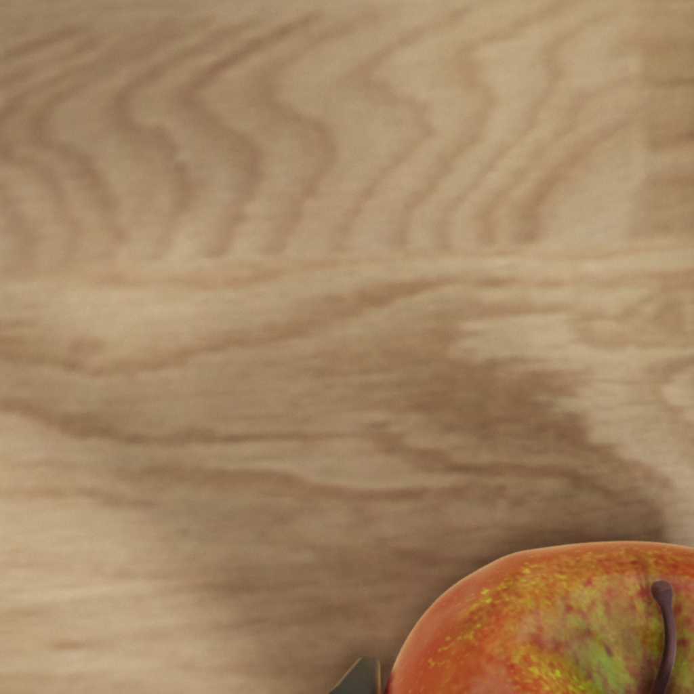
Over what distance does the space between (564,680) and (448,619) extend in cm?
1.8

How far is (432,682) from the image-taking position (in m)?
0.105

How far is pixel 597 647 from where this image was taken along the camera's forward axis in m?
0.109

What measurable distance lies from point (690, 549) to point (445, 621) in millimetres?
40

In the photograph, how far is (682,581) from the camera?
0.372ft

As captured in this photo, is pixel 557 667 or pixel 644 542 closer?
pixel 557 667

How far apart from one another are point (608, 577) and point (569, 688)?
2.0 cm

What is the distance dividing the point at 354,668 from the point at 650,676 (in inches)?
1.84

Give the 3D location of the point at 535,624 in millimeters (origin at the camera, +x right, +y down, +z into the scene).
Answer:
(26, 38, 108)

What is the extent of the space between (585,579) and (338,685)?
0.135ft

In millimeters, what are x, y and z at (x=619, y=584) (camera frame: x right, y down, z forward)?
(40, 34, 115)

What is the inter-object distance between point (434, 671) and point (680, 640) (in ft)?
0.112

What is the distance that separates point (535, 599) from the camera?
0.112m

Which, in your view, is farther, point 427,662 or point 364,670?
point 364,670

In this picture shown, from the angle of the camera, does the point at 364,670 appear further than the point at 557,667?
Yes

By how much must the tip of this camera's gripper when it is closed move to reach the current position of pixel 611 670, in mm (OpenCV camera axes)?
(-8, -20, -27)

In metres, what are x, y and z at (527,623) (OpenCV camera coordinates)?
(0.025, 0.038, 0.108)

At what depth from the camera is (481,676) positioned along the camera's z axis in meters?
0.101

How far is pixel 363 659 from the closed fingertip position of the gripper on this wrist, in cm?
4.2

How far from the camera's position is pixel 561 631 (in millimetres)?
109

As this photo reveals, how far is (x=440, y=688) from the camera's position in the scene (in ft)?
0.338

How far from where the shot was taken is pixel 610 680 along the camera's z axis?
0.348 ft

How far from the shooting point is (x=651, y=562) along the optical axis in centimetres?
11.8
